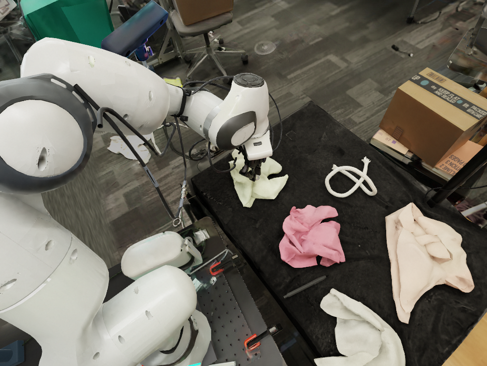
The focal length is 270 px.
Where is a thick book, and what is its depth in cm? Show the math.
Position in the image: (388, 143)
Edges: (374, 134), (404, 155)
Size in the image = sqrt((404 - 374)**2 + (155 - 134)**2) = 37 px
True size ~ 18.0 cm
Depth = focal length * true size / size in the image = 270 * 18.0 / 37 = 131.4 cm
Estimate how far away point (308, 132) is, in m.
1.06
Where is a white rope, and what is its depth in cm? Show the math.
Position in the image: (349, 192)
Edges: (325, 185), (368, 176)
Size in the image = sqrt((368 - 325)**2 + (185 - 176)**2) = 44 px
True size ~ 13.4 cm
Depth = focal length * true size / size in the image = 270 * 13.4 / 44 = 82.2 cm
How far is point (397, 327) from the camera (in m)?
0.70
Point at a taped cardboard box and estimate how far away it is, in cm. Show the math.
Position in the image: (434, 109)
Edges: (398, 87), (468, 139)
Size in the image = sqrt((468 - 398)**2 + (139 - 87)**2) = 87 px
True size ~ 39.2 cm
Depth = focal length * true size / size in the image = 270 * 39.2 / 87 = 121.7 cm
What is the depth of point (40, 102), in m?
0.24
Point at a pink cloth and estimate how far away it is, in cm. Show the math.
Position in the image: (319, 235)
Edges: (310, 204), (312, 265)
Size in the image = sqrt((312 - 310)**2 + (265 - 204)**2) = 61 px
True size ~ 19.0 cm
Depth = focal length * true size / size in the image = 270 * 19.0 / 61 = 84.1 cm
